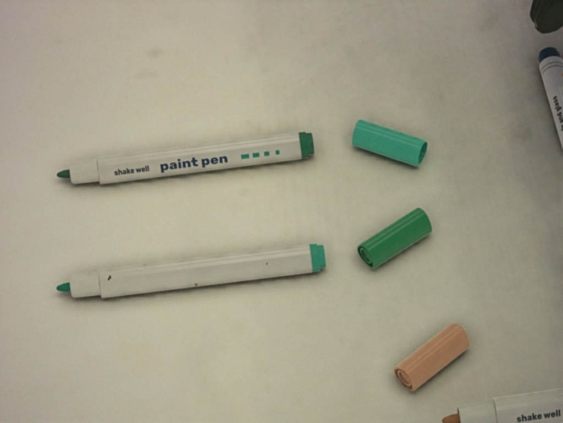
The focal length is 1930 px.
The white paint pen at (315, 256) is how far from the camera, in centimeters? 79.7
The salmon cap at (456, 345) is how far from the camera, in centimeters? 76.7
The green cap at (392, 244) is how far from the camera, in centimeters? 79.9
The spot at pixel (285, 11) is how far from the camera, in centimeters? 89.5
The teal cap at (390, 140) is how far from the camera, in centimeters? 83.0
The spot at pixel (154, 292) is how far from the camera, in centimeters? 80.2
Work out how far the spot at pixel (561, 324) is from the camera's viewpoint. (in centimeters) 78.3
Is the spot at pixel (341, 42) less than 200 centimetres out from the lens? yes
